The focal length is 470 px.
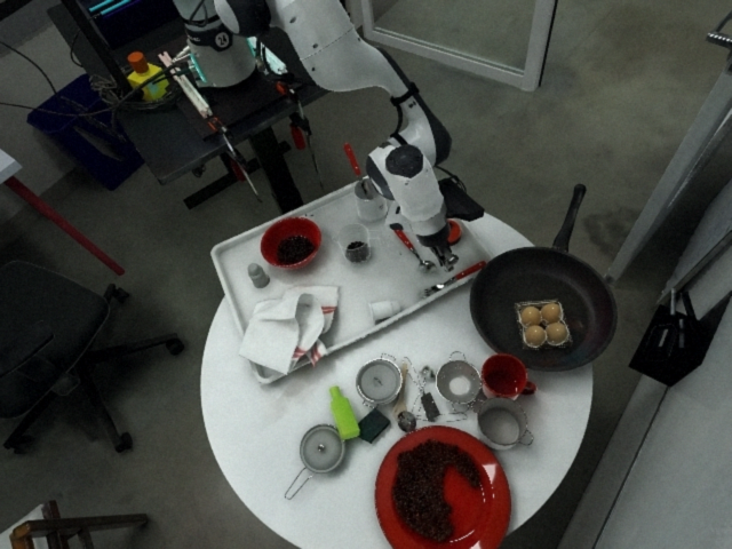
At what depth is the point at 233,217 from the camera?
92.45 inches

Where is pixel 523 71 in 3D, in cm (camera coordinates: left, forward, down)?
(-84.8, 251.1, -109.5)

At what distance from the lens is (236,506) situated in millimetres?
1640

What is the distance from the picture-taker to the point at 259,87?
123.2 centimetres

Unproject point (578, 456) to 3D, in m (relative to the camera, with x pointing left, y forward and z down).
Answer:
(-0.716, 1.572, 0.616)

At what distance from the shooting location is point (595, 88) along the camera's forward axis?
8.108ft

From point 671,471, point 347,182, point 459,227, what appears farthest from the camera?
point 347,182

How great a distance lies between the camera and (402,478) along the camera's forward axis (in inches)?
36.81

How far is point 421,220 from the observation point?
2.999 ft

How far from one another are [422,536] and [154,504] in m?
1.226

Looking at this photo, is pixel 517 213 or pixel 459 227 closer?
pixel 459 227

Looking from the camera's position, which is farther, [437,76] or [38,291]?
[437,76]

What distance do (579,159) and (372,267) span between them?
1.535m

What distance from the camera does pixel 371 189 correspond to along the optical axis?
1281 mm

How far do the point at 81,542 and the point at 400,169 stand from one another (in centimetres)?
132.7

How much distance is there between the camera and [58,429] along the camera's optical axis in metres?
1.883

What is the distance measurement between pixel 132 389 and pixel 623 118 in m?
2.620

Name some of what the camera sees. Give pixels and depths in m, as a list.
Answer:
- office chair [38,333]: 1.382 m
- wooden chair [47,534]: 1.168 m
- grey metal container [494,415]: 0.980 m
- white towel [285,319]: 1.071 m
- red plate [477,525]: 0.879 m
